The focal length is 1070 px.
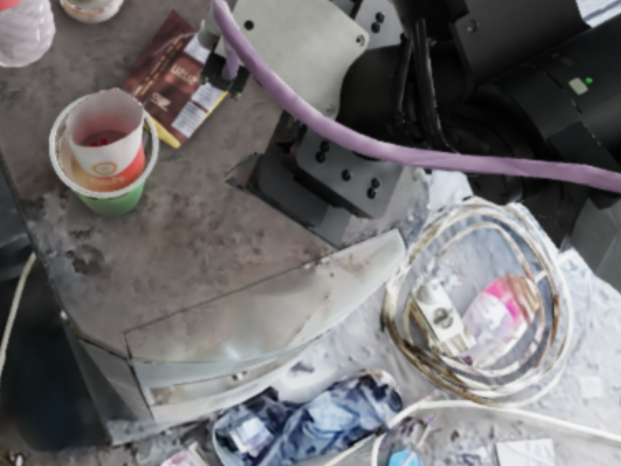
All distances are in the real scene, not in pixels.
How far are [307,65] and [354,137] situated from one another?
7.20 inches

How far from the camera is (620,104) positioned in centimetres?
39.9

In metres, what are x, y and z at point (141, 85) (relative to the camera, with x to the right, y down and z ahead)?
(-0.132, -0.115, 0.829)

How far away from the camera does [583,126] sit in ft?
1.293

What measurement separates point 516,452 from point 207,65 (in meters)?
1.522

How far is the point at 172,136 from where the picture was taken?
2.688ft

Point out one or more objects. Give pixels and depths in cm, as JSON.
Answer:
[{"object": "coiled cable", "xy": [384, 326], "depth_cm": 184.2}, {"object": "small pink packet", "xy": [191, 465], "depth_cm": 181.8}, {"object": "red white container", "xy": [93, 161], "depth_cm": 69.3}]

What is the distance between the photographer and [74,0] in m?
0.827

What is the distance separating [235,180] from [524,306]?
53.64 inches

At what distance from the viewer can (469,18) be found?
437 mm

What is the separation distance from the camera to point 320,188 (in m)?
0.548

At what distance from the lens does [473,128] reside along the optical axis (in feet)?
1.369

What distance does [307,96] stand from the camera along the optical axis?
527mm

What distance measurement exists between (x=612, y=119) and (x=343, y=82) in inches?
6.63

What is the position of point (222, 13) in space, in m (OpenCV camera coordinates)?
(-0.031, -0.076, 0.371)
